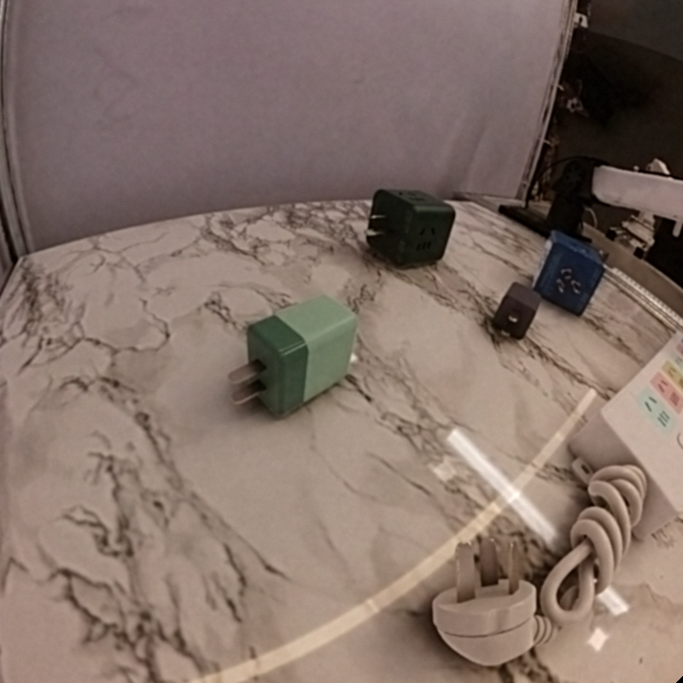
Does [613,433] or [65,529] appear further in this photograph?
[613,433]

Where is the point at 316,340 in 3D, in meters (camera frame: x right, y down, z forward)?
(-0.010, -0.001, 0.135)

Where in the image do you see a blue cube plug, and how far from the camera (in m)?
[575,266], 0.258 m

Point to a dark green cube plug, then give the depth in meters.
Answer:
(416, 224), 0.254 meters

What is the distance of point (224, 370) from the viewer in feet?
0.55

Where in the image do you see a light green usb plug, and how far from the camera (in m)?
(305,353), 0.132 m

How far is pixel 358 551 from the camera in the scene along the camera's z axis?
0.11 meters

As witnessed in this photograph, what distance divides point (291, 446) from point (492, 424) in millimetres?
105

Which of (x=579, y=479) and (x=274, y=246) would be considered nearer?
(x=579, y=479)

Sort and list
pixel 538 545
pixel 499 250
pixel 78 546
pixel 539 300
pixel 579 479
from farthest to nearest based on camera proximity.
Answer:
1. pixel 499 250
2. pixel 539 300
3. pixel 579 479
4. pixel 538 545
5. pixel 78 546

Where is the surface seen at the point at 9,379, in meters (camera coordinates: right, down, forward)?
(-0.195, 0.024, 0.127)

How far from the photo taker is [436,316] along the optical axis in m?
0.23

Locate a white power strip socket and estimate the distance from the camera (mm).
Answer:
(639, 445), 120 mm

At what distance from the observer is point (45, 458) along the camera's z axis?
0.343 ft

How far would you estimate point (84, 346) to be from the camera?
16.0cm

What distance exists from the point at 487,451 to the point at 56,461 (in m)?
0.20

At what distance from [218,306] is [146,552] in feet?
0.51

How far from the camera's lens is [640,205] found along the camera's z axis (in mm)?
312

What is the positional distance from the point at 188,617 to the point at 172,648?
0.045 feet

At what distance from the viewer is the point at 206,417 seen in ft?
0.47

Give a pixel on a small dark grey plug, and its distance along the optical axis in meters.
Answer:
(516, 312), 0.216 meters

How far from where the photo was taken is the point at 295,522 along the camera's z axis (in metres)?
0.11
